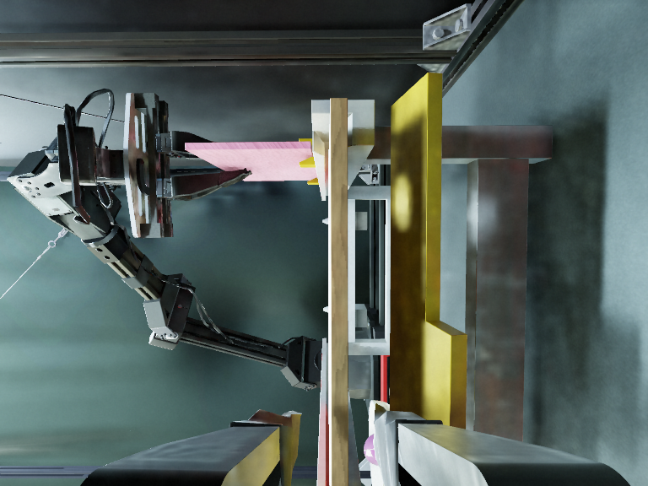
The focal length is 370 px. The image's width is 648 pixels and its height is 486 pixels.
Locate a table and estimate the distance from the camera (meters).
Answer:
[437,365], 0.131 meters

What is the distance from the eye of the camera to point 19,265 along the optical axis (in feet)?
3.08

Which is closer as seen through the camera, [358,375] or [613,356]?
[613,356]

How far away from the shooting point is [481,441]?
7.3 cm

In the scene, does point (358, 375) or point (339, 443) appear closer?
point (339, 443)

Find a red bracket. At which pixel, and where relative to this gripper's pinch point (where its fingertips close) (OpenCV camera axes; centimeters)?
(385, 368), offset (9.4, 14.1, 47.4)

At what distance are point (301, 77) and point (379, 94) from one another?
0.343ft

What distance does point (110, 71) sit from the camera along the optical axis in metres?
0.39

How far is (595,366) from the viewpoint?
0.17 meters

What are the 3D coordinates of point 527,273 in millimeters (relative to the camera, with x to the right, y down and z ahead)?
(126, 19, 231)

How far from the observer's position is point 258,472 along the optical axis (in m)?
0.07

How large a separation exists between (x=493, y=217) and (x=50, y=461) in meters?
1.25

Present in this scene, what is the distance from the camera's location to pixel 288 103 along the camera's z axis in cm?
48.9

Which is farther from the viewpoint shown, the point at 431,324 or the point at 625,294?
the point at 625,294

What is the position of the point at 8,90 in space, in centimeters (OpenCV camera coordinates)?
(-37.4, -18.0, 44.4)

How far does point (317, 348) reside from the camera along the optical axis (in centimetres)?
79.3

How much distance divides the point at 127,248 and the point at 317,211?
48.2cm

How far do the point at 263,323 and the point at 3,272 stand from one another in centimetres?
66.3

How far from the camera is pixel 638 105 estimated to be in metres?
0.15

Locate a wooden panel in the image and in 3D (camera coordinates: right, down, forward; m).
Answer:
[337, 126], at (0.004, -0.039, 0.128)
